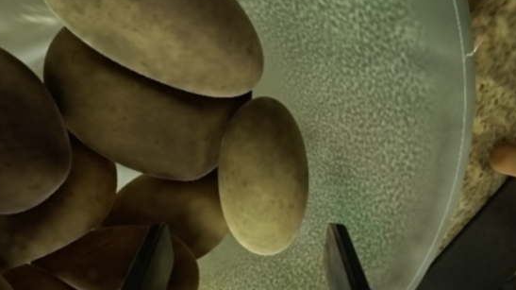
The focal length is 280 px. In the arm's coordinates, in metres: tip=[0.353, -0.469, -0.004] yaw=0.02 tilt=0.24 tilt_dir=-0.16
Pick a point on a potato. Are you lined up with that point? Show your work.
Potato: at (260, 138)
Spot straight below the gripper: (242, 212)
Gap right in the image ≈ 0.010 m
Gap up in the image ≈ 0.034 m
Image right, in the arm's axes = (cos(yaw), sin(yaw)) = (cos(0.02), sin(0.02)) = (1.000, 0.020)
Image up, in the arm's axes = (-sin(yaw), cos(yaw)) = (-0.020, 1.000)
Move = gap right * image right + gap up * image up = 0.010 * (1.000, 0.020) + 0.034 * (-0.020, 1.000) = (0.009, 0.034) m
Goal = tip + move = (0.353, -0.469) + (0.009, 0.034) = (0.362, -0.435) m
Length of the move = sqrt(0.009^2 + 0.034^2) = 0.035 m
Lined up (within 0.02 m)? 0.035 >= 0.02, so no
